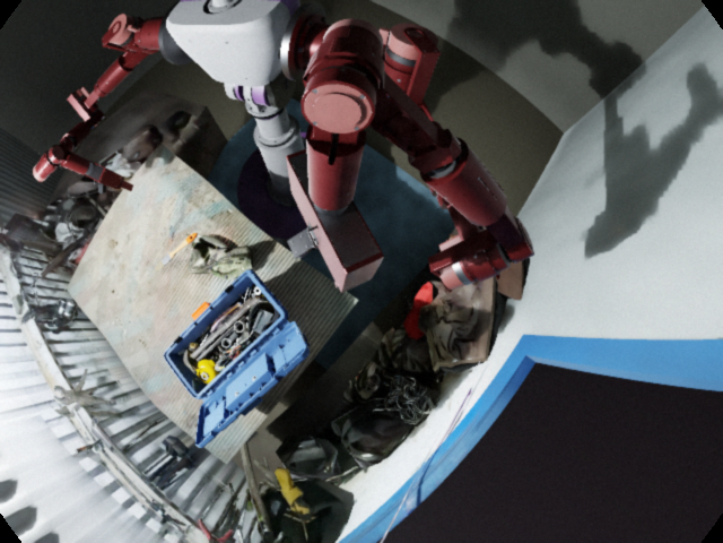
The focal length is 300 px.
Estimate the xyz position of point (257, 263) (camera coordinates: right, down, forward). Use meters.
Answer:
(-0.301, -0.024, 0.827)

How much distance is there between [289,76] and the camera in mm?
484

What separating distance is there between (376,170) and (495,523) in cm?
168.4

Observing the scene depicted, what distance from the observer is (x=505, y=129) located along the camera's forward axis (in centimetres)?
180.0

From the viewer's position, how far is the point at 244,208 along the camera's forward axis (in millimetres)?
1285

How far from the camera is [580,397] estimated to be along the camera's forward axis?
456mm

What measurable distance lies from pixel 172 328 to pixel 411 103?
0.894 metres

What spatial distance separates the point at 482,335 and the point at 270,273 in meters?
0.663

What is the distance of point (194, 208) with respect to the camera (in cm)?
83.9

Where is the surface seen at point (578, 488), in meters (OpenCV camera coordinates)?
(0.354, 0.352, 0.303)

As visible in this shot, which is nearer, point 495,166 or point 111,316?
point 111,316

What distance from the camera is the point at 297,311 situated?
32.10 inches

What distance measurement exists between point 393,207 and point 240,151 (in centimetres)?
101.0

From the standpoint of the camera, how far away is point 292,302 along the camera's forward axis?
0.818m

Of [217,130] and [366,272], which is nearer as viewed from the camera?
[366,272]

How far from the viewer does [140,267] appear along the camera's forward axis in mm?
800

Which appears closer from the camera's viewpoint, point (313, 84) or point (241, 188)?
point (313, 84)
